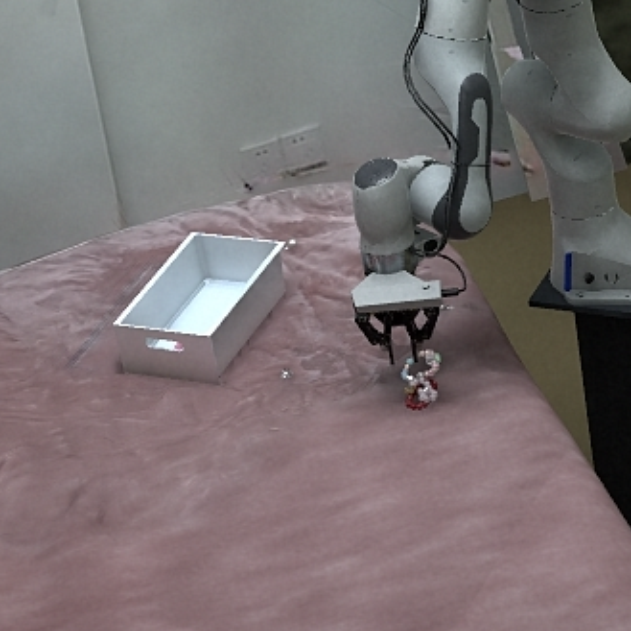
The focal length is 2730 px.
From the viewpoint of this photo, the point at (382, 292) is 4.23 m away.
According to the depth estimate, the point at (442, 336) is 4.49 m from the camera.
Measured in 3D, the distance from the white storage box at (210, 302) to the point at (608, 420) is 0.72 m.
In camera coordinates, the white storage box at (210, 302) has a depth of 4.70 m.
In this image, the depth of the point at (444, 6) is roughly 4.13 m.
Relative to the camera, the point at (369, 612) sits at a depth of 3.91 m.
